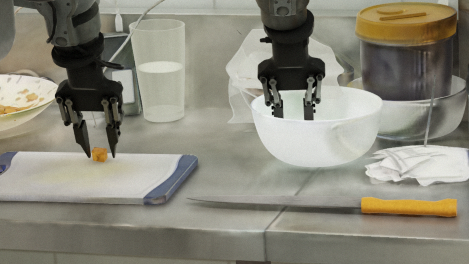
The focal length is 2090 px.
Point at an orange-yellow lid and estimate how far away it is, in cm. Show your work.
Location: (385, 23)
Edges: (355, 22), (456, 22)
Apparent span = 456 - 355 = 101 px
Real span ~ 14.4 cm
Distance = focal length * real span / apparent span = 2090 * 14.4 / 101 = 298.0 cm
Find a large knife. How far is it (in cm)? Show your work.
Location: (367, 203)
Edges: (214, 202), (457, 207)
Apparent span = sqrt((457 - 214)**2 + (207 - 202)**2) = 243 px
Real span ~ 32.4 cm
Distance = focal length * real span / apparent span = 2090 * 32.4 / 243 = 278.7 cm
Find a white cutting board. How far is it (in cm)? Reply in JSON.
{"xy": [130, 177], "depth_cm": 288.7}
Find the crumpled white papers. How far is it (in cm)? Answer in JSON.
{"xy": [432, 171], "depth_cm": 282.9}
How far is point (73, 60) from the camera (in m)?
2.82
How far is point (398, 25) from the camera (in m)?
2.96
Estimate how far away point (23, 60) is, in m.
3.31
